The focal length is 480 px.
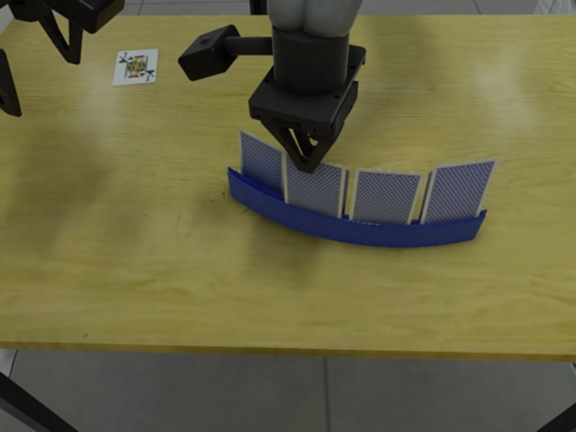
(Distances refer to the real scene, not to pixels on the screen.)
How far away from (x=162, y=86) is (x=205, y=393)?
0.776 m

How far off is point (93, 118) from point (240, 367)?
0.765m

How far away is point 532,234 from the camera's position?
532mm

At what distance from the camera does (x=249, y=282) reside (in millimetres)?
501

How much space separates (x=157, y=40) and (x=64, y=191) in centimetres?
33.4

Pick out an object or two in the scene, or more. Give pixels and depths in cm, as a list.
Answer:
- blue curved card holder (400,238): 51.1 cm

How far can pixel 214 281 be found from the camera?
1.650ft

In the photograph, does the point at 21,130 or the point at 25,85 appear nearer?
the point at 21,130

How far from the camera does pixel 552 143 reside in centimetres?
62.0

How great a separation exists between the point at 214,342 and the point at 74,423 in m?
0.884

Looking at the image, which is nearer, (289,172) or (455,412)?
(289,172)

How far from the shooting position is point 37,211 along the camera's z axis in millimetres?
568

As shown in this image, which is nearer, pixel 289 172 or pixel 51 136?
pixel 289 172

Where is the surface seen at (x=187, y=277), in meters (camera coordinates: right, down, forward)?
(-0.106, 0.065, 0.506)

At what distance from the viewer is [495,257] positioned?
1.686 feet

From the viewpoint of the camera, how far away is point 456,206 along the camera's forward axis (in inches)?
19.21

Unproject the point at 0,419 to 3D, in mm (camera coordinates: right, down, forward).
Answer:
(-682, 483, 1148)

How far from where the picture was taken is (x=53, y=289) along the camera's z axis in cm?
50.1
